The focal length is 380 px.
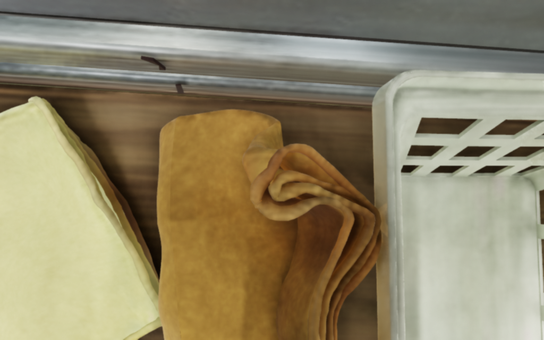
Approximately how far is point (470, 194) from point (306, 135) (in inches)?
2.71

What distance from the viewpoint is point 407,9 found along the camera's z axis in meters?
0.093

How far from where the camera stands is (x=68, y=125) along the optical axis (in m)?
0.145

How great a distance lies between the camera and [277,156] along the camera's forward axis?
0.082 meters

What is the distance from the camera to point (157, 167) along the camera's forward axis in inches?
5.72

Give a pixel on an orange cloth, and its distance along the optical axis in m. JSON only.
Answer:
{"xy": [272, 245], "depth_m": 0.110}

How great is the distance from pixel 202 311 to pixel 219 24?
0.081 m

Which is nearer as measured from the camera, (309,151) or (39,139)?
(309,151)

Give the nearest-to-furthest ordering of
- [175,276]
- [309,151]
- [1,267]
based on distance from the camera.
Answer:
1. [309,151]
2. [175,276]
3. [1,267]

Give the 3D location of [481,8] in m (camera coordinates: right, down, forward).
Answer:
(0.051, -0.039, 0.091)

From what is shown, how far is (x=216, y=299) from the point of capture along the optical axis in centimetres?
10.5

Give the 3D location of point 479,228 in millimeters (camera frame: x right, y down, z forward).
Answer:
(81, 23, 148)

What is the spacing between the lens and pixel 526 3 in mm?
88

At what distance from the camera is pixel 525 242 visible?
14.8 centimetres

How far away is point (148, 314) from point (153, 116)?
0.240 feet

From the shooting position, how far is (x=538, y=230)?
0.485 feet

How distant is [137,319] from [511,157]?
14.4 centimetres

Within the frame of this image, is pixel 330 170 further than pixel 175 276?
No
